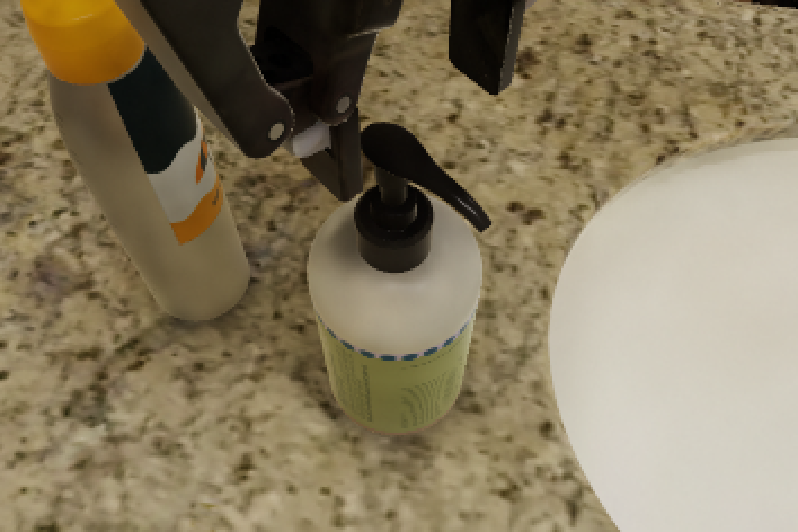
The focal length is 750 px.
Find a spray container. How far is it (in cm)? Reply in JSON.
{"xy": [107, 122], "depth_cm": 26.1}
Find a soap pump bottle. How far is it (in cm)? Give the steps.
Position in the image: (395, 316)
Edges: (316, 314), (475, 314)
Size in the image = 475 - 316 = 159 px
True size ~ 5.9 cm
Depth = focal length * true size / size in the image = 750 * 5.9 / 159 = 27.8 cm
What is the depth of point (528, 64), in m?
0.48
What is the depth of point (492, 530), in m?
0.34
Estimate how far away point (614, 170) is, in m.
0.44
